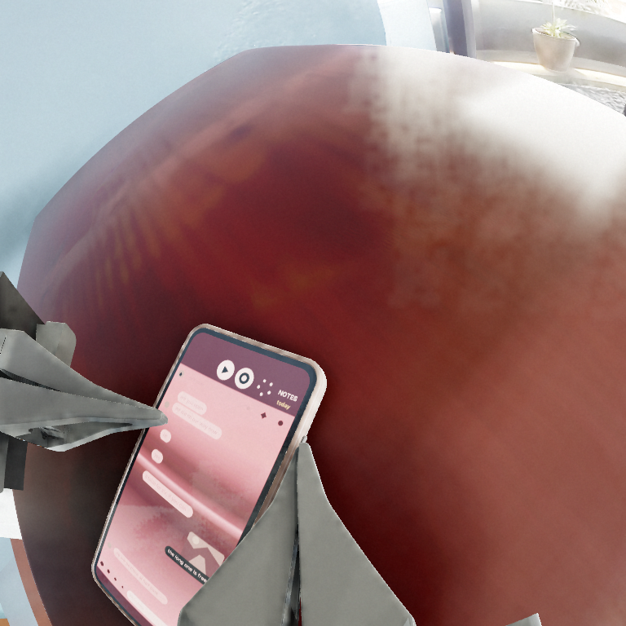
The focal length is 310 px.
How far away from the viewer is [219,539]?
3.85 inches

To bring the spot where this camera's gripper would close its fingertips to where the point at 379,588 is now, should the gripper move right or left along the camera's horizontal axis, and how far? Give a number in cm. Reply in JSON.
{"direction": "right", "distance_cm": 1.6}

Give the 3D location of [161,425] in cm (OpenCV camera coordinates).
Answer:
(-7.1, 5.3, 13.0)

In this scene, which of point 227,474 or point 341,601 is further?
point 227,474

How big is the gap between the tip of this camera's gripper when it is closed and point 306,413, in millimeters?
16

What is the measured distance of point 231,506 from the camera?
0.340ft

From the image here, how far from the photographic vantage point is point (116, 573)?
0.097 metres

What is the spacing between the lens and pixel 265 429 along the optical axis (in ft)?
0.379

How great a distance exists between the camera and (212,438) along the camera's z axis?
120mm

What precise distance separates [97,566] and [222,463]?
10.8 centimetres

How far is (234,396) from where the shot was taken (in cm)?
12.7

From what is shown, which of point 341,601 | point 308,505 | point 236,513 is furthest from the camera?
point 236,513

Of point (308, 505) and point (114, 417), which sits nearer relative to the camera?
point (308, 505)

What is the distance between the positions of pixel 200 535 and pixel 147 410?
0.187 ft

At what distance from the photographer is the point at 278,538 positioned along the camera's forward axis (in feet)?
0.197

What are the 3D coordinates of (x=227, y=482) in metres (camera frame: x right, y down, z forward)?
(-0.034, 0.067, 0.109)

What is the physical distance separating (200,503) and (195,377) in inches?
2.25

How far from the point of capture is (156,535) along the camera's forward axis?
10.4cm

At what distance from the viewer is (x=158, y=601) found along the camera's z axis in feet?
0.283

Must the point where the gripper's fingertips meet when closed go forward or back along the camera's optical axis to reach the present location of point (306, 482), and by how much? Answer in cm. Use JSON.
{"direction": "back", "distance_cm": 2.9}

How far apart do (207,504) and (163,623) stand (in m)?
0.072

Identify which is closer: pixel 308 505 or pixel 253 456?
pixel 308 505

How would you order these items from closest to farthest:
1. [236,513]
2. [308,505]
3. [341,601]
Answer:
[341,601] < [308,505] < [236,513]

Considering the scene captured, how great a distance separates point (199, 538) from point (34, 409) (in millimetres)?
83

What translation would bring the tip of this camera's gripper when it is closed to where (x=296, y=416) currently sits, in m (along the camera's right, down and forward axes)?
(-0.003, -0.013, 0.006)

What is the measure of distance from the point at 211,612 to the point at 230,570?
1.2 centimetres

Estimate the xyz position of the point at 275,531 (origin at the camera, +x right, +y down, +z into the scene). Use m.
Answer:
(-0.009, 0.052, 0.062)
